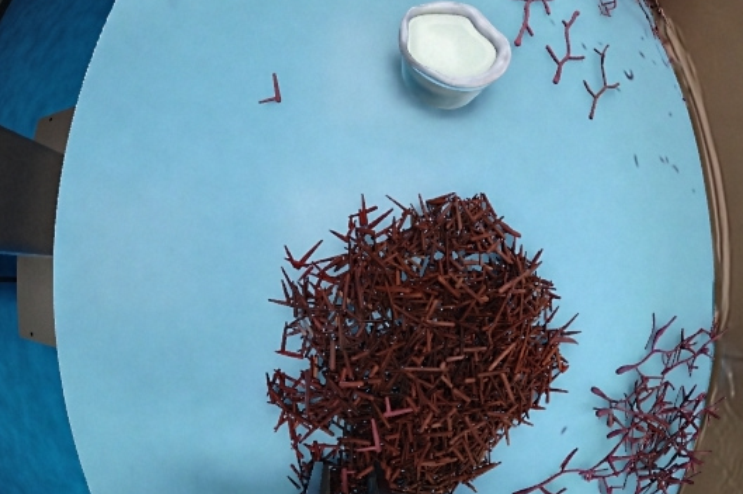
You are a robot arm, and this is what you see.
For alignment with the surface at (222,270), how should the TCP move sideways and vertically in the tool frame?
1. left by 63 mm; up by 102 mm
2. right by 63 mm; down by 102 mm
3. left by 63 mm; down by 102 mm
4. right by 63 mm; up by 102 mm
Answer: 1. left by 63 mm; up by 102 mm
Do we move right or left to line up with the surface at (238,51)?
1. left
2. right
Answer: 1. left
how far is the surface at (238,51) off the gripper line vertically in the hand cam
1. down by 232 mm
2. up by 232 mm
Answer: 2. up by 232 mm
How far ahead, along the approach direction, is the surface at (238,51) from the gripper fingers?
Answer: 17 mm
